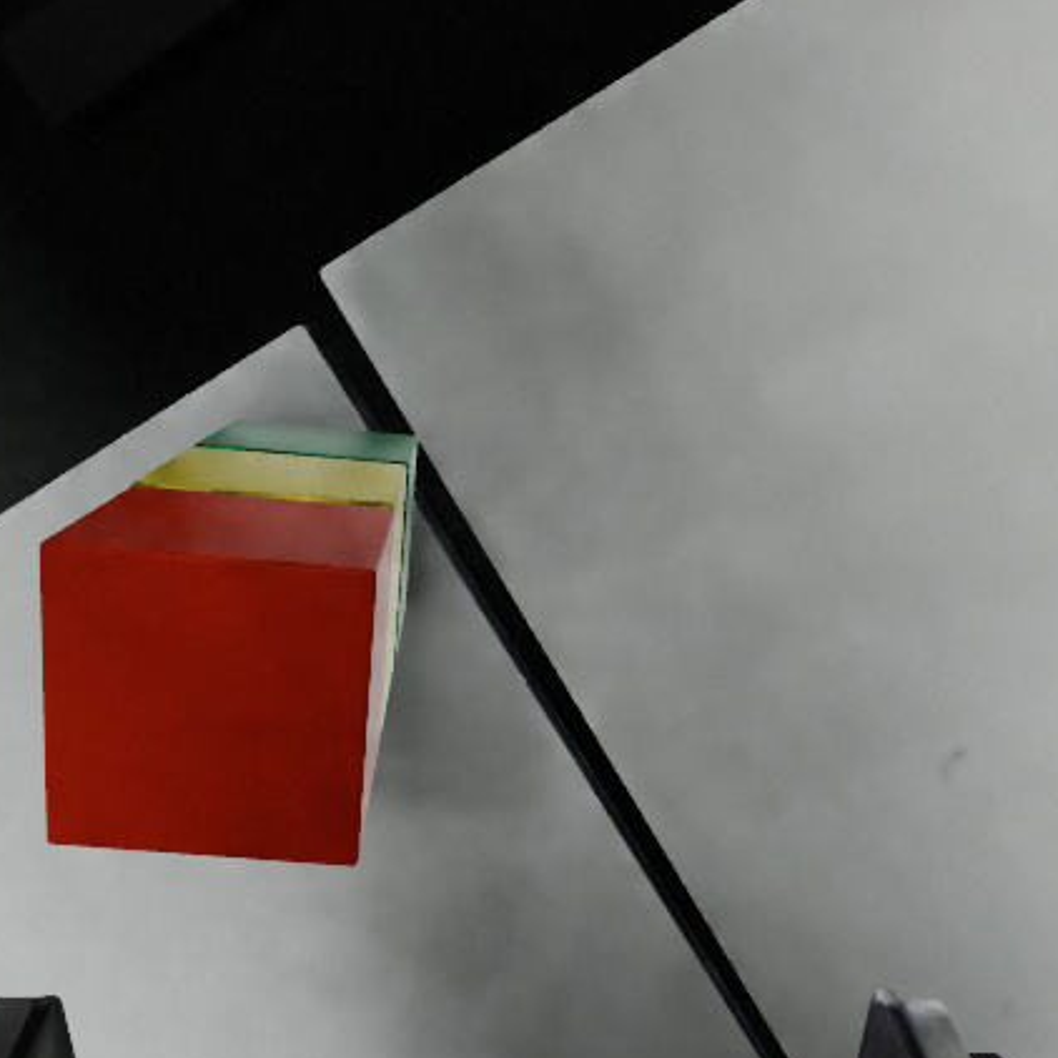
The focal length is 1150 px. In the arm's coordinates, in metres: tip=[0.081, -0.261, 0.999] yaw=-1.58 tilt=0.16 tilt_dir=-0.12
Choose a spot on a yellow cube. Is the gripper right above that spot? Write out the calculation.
Yellow cube: at (309, 477)
Spot straight below the gripper: (464, 373)
Offset right in the picture ≈ -0.031 m
Offset up in the picture ≈ 0.040 m (as if seen from straight overhead; perspective puts the point's pixel below the landing spot)
Picture right, in the arm's axes = (cos(yaw), sin(yaw)) = (cos(-1.58), sin(-1.58)) = (-0.009, -1.000)
Picture up, in the arm's axes = (-sin(yaw), cos(yaw)) = (1.000, -0.009)
Move = offset right * picture right + offset up * picture up = -0.031 * (-0.009, -1.000) + 0.040 * (1.000, -0.009) = (0.040, 0.031) m
Target = tip + move = (0.081, -0.261) + (0.040, 0.031) = (0.121, -0.230) m
Distance to move = sqrt(0.040^2 + 0.031^2) = 0.051 m
Lined up (within 0.02 m)? 0.051 >= 0.02, so no
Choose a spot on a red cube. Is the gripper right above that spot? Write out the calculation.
Red cube: at (204, 600)
Spot straight below the gripper: (464, 373)
Offset right in the picture ≈ -0.038 m
Offset up in the picture ≈ 0.034 m (as if seen from straight overhead; perspective puts the point's pixel below the landing spot)
Picture right, in the arm's axes = (cos(yaw), sin(yaw)) = (cos(-1.58), sin(-1.58)) = (-0.009, -1.000)
Picture up, in the arm's axes = (-sin(yaw), cos(yaw)) = (1.000, -0.009)
Move = offset right * picture right + offset up * picture up = -0.038 * (-0.009, -1.000) + 0.034 * (1.000, -0.009) = (0.034, 0.038) m
Target = tip + move = (0.081, -0.261) + (0.034, 0.038) = (0.115, -0.223) m
Distance to move = sqrt(0.034^2 + 0.038^2) = 0.051 m
Lined up (within 0.02 m)? 0.051 >= 0.02, so no
